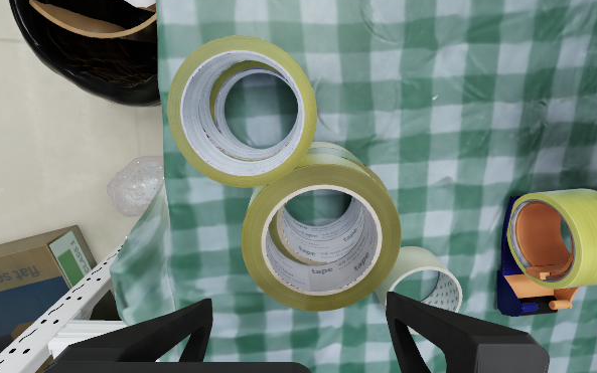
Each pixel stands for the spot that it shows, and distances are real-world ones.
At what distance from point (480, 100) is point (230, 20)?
0.851 ft

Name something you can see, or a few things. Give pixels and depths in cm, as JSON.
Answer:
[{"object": "waste bin", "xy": [58, 17], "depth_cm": 46.5}, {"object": "thick tape roll", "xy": [364, 269], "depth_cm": 23.4}, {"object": "tape dispenser", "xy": [529, 233], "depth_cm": 35.2}, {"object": "yellow tape roll", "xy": [592, 261], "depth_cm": 27.1}]

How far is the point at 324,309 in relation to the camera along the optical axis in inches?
9.45

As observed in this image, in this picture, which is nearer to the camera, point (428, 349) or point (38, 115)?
point (428, 349)

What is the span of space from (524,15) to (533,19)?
0.033ft

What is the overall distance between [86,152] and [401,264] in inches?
29.61

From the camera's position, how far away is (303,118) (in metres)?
0.199

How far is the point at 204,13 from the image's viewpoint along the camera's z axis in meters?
0.291

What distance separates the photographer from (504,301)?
37.1cm

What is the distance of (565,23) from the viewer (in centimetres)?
30.7

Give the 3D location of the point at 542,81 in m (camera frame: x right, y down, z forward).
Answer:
(0.247, -0.106, 0.322)

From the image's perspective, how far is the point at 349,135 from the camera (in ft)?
1.076

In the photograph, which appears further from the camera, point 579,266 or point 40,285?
point 40,285

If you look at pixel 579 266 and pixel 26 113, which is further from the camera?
pixel 26 113

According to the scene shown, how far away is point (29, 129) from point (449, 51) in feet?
2.846

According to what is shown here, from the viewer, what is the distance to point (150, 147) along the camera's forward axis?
753 millimetres

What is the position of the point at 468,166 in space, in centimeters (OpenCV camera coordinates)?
(18.4, -2.2, 34.4)

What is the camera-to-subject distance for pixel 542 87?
0.324 m
